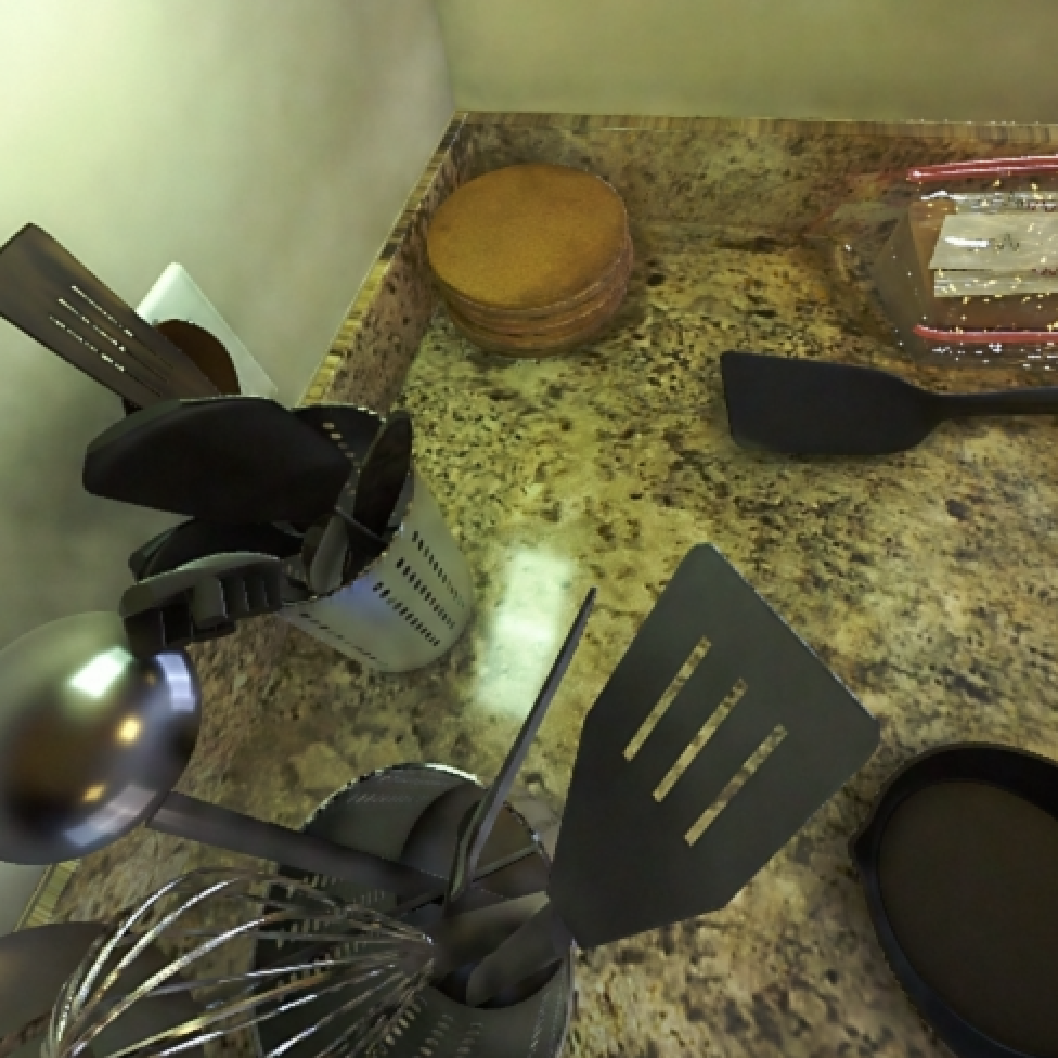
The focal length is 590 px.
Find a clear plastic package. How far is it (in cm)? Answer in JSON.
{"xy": [935, 274], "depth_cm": 44.5}
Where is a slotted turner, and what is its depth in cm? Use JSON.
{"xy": [623, 868], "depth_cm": 18.1}
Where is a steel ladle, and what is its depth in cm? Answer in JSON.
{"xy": [53, 701], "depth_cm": 18.1}
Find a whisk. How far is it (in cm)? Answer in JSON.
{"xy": [452, 935], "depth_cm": 24.8}
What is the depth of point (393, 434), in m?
0.276
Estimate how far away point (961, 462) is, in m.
0.444
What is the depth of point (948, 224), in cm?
44.5
